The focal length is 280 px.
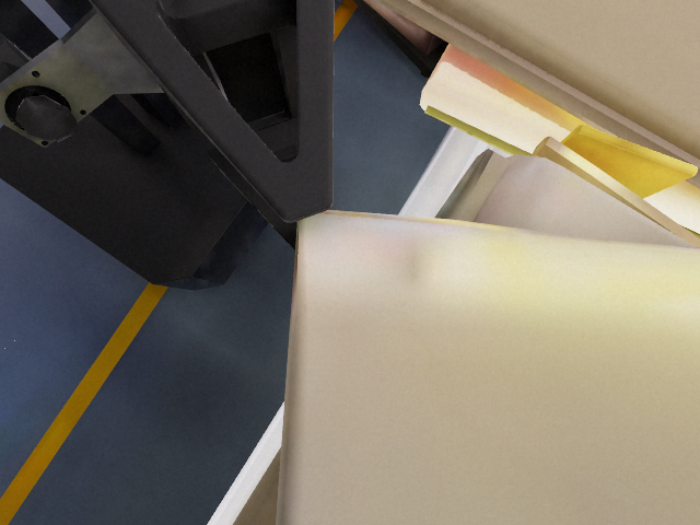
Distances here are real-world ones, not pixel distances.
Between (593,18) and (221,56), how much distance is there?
0.222 meters

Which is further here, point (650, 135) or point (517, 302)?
point (650, 135)

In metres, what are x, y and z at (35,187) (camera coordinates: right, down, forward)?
(-0.738, -0.175, 0.612)

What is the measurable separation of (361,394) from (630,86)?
23.3 cm

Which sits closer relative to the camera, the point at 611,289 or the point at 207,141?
the point at 611,289

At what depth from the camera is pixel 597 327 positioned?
0.343ft

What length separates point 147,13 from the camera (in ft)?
0.217

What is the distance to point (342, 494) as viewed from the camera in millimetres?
88

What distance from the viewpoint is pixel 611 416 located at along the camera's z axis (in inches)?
3.95

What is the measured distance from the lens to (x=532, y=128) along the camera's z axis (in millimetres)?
202

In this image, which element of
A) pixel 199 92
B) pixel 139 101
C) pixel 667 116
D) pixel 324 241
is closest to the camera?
pixel 199 92

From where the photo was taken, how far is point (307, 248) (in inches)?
3.85

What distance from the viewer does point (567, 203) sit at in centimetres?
14.2

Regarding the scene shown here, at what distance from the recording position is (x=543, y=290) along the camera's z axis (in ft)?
0.343

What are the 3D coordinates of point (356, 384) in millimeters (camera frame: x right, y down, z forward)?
(1, 40, 93)

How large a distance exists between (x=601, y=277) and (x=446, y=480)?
0.088 meters

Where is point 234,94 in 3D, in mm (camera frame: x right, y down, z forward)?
(-62, -88, 145)

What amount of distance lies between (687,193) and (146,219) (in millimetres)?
813

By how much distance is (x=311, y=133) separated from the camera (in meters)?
0.077

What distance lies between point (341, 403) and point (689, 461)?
115 mm

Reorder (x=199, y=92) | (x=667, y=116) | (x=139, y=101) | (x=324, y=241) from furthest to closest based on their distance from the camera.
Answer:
(x=139, y=101) → (x=667, y=116) → (x=324, y=241) → (x=199, y=92)

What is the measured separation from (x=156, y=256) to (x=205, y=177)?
0.700 feet
